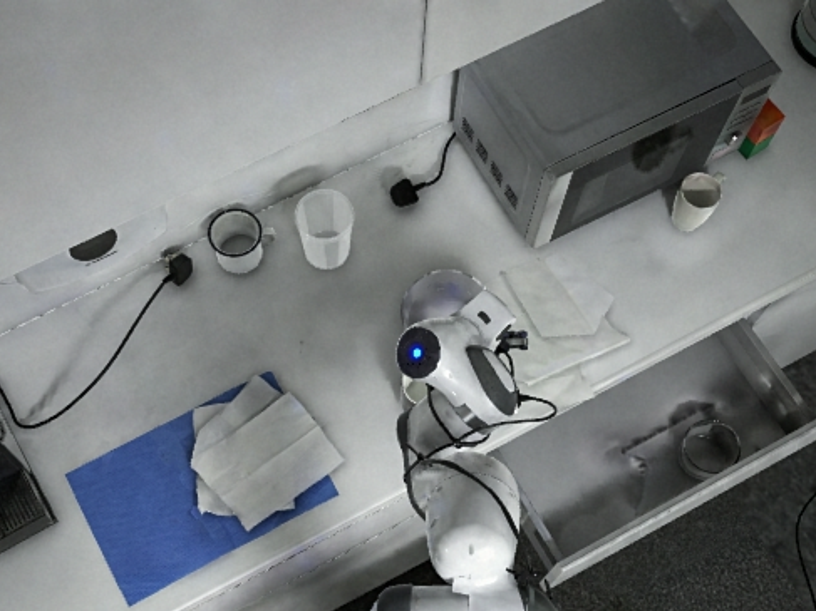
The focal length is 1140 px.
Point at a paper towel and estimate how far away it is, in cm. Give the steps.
Location: (210, 436)
Opposite edges: (194, 444), (269, 385)
Size in pixels = sqrt((269 - 194)^2 + (444 - 385)^2) = 95 px
Physical size ≈ 16.1 cm
Distance from the camera = focal length * physical size / size in pixels = 1140 * 16.1 / 95 = 193.2 cm
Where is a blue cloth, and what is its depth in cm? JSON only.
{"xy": [136, 524], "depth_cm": 185.4}
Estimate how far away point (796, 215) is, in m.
2.03
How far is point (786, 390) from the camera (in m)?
2.06
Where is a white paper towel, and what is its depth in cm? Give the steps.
Location: (255, 466)
Opposite edges: (218, 496), (317, 425)
Size in pixels = sqrt((317 - 218)^2 + (496 - 425)^2) = 122 px
Physical size ≈ 20.1 cm
Distance from the camera = focal length * physical size / size in pixels = 1140 * 20.1 / 122 = 187.8 cm
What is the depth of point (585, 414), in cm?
212.1
